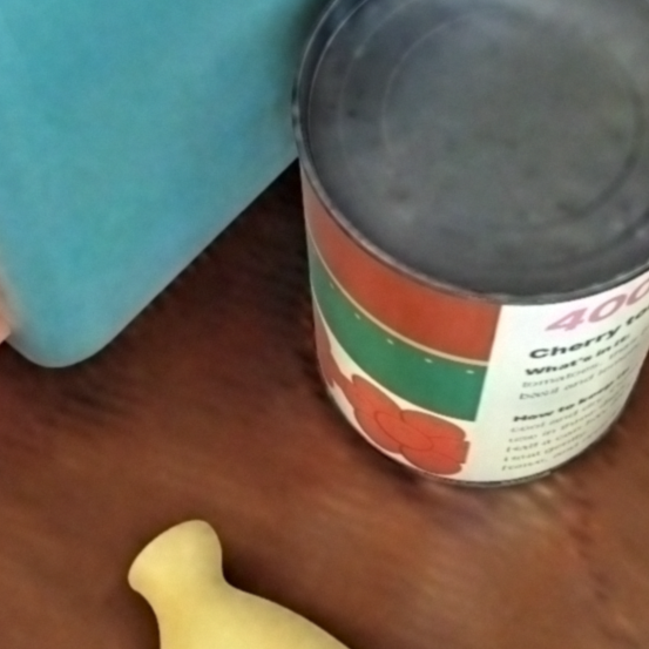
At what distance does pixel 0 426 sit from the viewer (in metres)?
0.28

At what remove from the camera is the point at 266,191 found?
30.1 cm

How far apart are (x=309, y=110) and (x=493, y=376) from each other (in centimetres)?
4.9

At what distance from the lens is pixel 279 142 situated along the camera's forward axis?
261mm

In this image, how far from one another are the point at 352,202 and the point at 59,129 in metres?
0.04

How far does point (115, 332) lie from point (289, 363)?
0.04 metres

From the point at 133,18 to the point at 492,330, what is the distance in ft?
0.22

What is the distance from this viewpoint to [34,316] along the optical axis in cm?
24.0

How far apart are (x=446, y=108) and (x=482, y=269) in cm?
2.7

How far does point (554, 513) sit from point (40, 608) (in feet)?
0.31

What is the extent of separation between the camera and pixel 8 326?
0.27 metres

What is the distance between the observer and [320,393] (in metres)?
0.28

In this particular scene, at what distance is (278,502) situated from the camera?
0.898 ft

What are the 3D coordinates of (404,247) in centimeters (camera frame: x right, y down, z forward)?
(1.1, -1.1, 20.7)

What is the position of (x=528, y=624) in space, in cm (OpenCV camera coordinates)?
(3.7, 5.4, 26.2)

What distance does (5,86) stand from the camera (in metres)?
0.18

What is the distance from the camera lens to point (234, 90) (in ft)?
0.76

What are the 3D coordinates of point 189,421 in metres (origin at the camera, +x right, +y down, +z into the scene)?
(-0.026, 0.019, 0.281)
